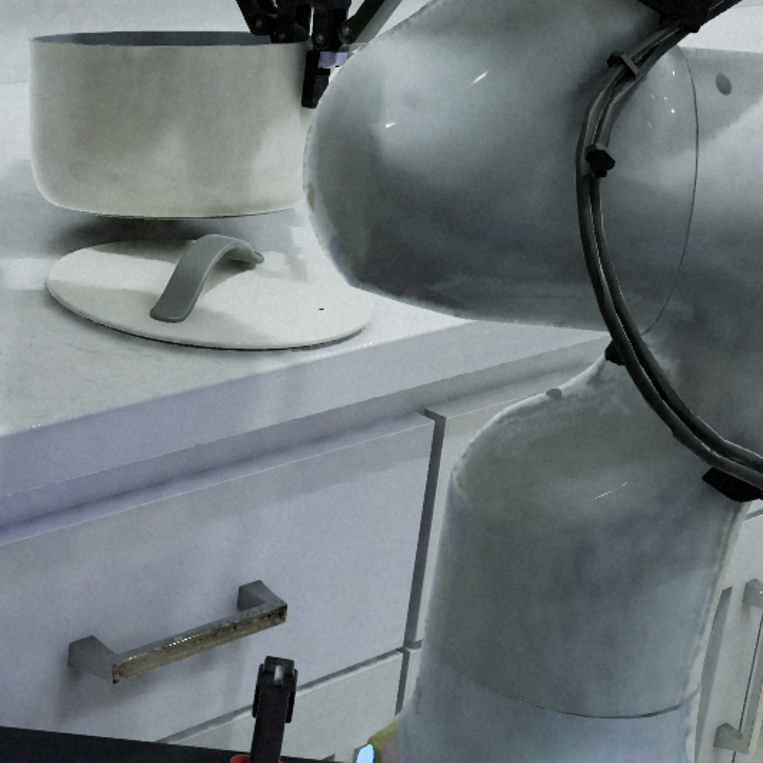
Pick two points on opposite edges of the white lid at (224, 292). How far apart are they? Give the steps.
True size ≈ 20.0 cm
Endpoints: (47, 280), (371, 303)
Size in pixels = sqrt((371 - 47)^2 + (303 - 280)^2) = 325 px
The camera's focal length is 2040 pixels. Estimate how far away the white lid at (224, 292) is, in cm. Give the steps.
Depth = focal length * true size / size in pixels = 2040 * 20.0 / 325 = 125.5 cm
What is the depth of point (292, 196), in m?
1.320
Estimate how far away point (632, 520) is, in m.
0.745
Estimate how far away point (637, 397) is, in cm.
76.7
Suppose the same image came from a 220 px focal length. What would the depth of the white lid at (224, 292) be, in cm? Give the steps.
Depth = focal length * true size / size in pixels = 220 * 20.0 / 325 = 13.5 cm
